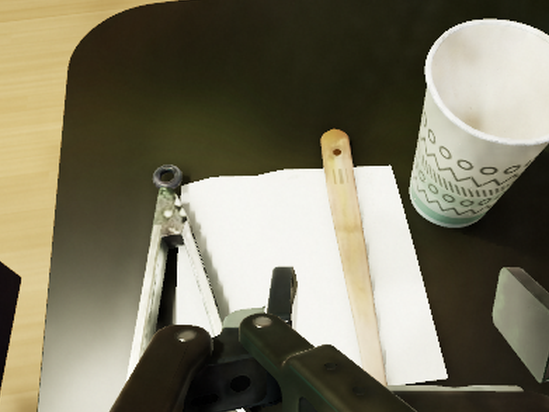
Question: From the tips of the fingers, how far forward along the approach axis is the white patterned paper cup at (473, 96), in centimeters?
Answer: 17.5cm from the fingertips.

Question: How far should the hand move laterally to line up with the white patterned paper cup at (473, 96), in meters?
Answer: It's 0.084m to the right.

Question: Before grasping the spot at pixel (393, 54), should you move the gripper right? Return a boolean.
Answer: true

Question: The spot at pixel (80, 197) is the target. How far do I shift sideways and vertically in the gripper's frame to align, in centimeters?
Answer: To line the gripper up with the spot at pixel (80, 197) in its own frame, it should move 20.0cm to the left and 1.9cm down.

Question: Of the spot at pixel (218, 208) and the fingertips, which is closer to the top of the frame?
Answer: The spot at pixel (218, 208) is closer to the top edge than the fingertips.

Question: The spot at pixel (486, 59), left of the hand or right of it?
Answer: Pretty sure it's right.

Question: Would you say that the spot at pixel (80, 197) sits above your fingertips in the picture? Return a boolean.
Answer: True.

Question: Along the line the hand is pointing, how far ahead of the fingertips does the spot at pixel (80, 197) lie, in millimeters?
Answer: It's 194mm.

